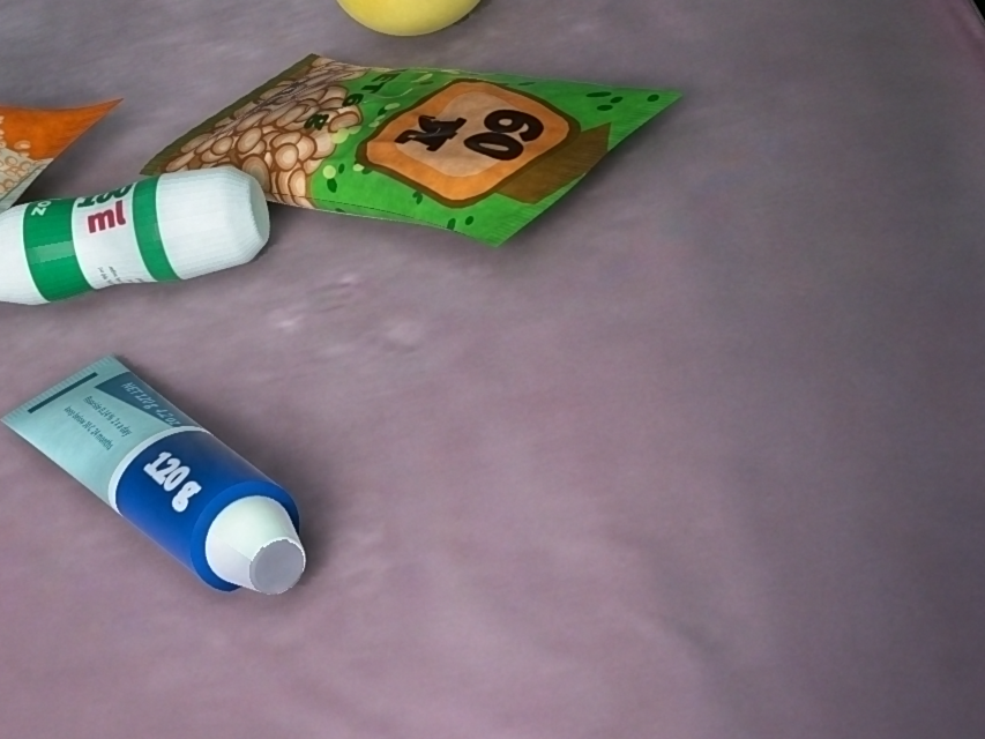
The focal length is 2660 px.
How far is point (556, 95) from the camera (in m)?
0.99
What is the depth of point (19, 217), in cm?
98.6
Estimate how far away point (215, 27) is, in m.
1.19
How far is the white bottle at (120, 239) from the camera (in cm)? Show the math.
True size ≈ 3.5 cm
Edge pixels: (112, 190), (128, 282)
Size in pixels = √((128 − 112)² + (282 − 190)²) = 93 px
Distance from the camera = focal length × true size ÷ size in pixels = 2660 × 3.5 ÷ 93 = 100.1 cm
